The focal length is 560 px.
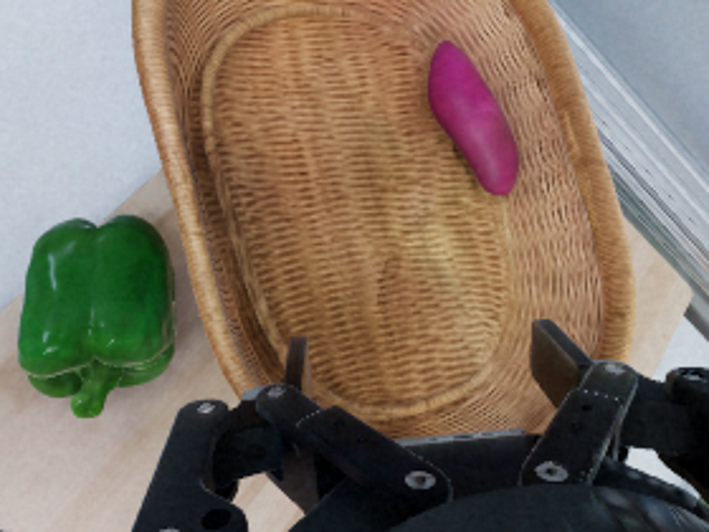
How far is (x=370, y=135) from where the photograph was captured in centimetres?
37.0

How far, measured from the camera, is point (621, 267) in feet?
1.156

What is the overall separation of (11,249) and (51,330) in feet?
0.317

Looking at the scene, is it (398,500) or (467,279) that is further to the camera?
(467,279)

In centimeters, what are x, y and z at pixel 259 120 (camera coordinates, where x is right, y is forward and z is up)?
(-5.9, 34.3, 8.9)

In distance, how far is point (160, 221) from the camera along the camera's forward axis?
1.023 feet

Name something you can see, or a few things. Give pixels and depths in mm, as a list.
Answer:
- purple vegetable (495, 160): 372 mm
- green bell pepper (72, 279): 235 mm

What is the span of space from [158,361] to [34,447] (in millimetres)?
73

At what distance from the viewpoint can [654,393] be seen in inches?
6.01

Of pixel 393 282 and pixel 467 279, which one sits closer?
pixel 393 282

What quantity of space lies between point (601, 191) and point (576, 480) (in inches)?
11.28

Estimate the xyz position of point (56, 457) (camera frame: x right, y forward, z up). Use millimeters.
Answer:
(-147, 265, -94)

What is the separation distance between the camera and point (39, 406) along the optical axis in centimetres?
26.7

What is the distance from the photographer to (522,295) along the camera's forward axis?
1.284ft

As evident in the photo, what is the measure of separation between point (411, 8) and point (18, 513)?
386 mm

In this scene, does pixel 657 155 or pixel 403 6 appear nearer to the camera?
pixel 403 6

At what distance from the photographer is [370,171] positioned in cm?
36.5

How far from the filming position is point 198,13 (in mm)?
324
